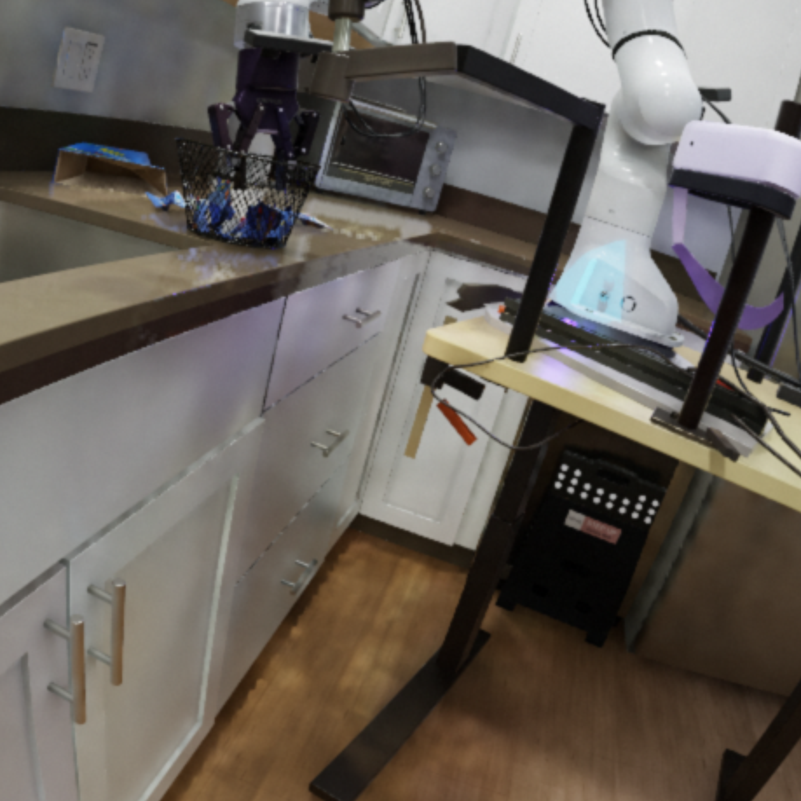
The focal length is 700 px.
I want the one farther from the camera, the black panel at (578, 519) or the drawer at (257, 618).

The black panel.

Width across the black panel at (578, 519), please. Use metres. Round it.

~0.3m.

